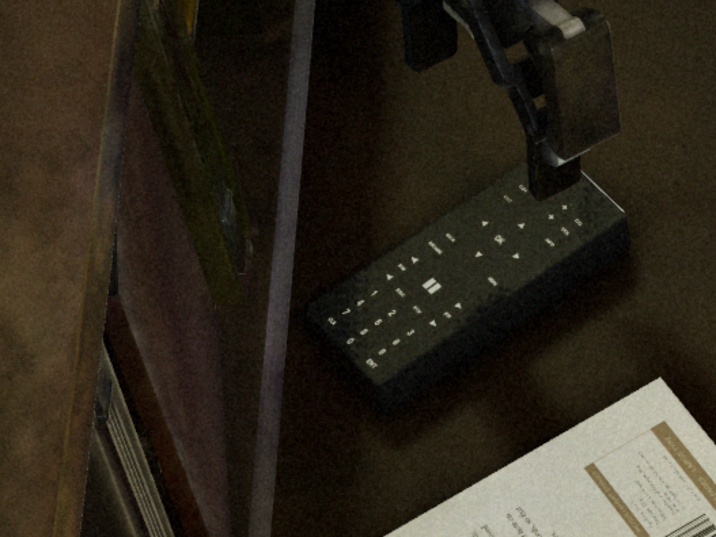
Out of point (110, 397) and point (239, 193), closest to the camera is point (110, 397).
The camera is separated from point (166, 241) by 1.46 meters.
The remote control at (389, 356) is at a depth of 1.53 meters.
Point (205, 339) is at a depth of 1.53 meters.
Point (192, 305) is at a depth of 1.51 meters.
